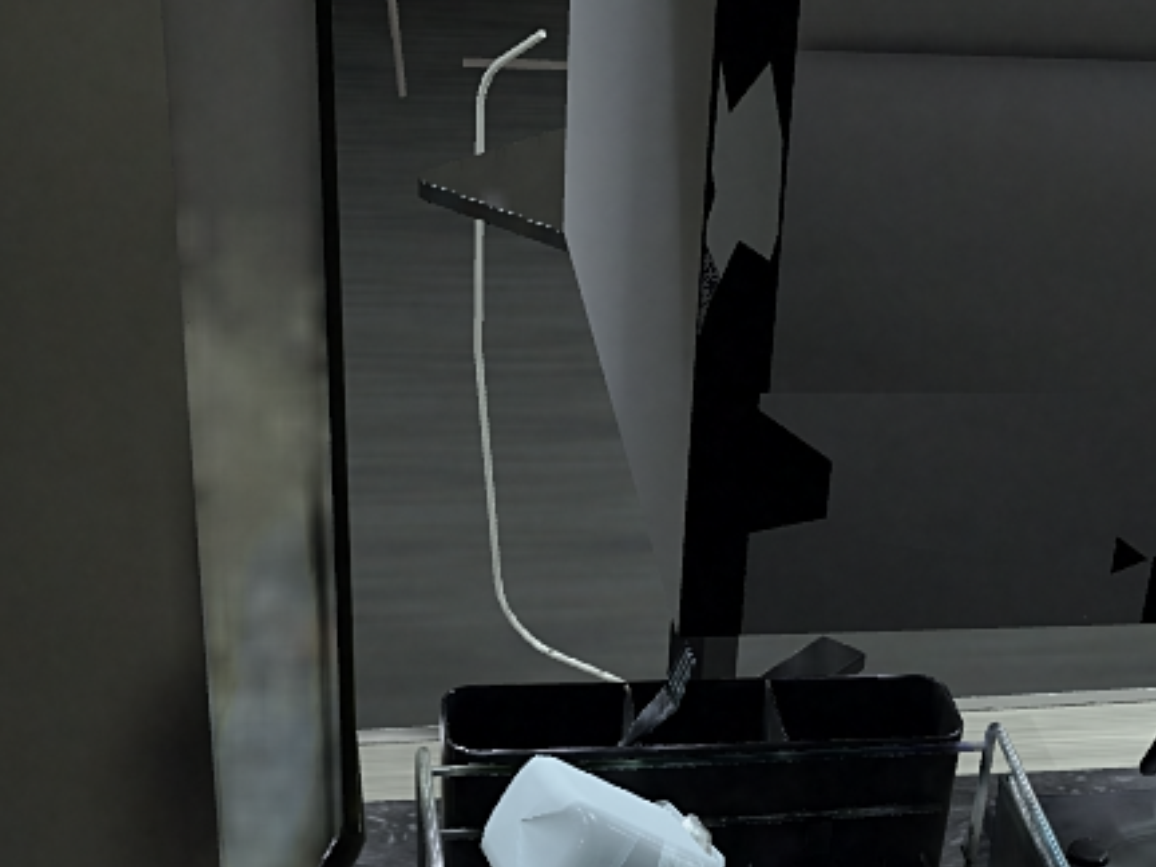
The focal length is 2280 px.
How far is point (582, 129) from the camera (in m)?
0.768
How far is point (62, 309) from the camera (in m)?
0.509
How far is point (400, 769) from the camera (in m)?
2.785
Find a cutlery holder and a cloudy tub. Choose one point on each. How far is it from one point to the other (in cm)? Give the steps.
Cutlery holder: pixel (889, 721), depth ≈ 119.1 cm
Cloudy tub: pixel (549, 849), depth ≈ 96.8 cm
Gap across the image ≈ 15.4 cm
Depth gap = 119.1 - 96.8 = 22.3 cm
Total distance = √(gap across the image² + depth gap²) = √(15.4² + 22.3²) = 27.1 cm
